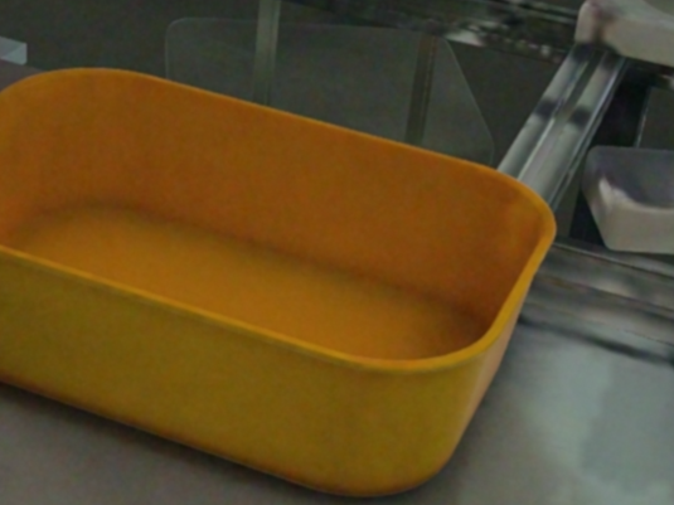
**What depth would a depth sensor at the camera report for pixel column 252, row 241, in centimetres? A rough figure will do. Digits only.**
66

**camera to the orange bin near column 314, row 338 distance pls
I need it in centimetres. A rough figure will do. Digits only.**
60

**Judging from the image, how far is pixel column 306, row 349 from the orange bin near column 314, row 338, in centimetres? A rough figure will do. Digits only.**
12

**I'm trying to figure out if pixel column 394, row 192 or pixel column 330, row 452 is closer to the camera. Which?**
pixel column 330, row 452

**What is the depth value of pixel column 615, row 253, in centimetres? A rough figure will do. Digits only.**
70

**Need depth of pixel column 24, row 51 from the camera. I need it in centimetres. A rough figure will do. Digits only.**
84

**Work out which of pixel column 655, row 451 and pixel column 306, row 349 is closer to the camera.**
pixel column 306, row 349

